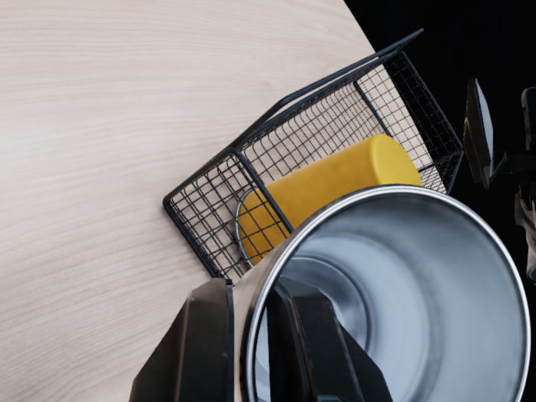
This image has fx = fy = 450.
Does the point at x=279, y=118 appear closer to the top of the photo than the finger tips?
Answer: yes
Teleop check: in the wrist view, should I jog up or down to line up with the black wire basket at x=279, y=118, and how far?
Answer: up by 0.006m
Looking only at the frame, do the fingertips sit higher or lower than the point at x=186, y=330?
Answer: higher
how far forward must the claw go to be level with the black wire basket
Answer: 0.184m
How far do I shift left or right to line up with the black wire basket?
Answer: right by 0.024m
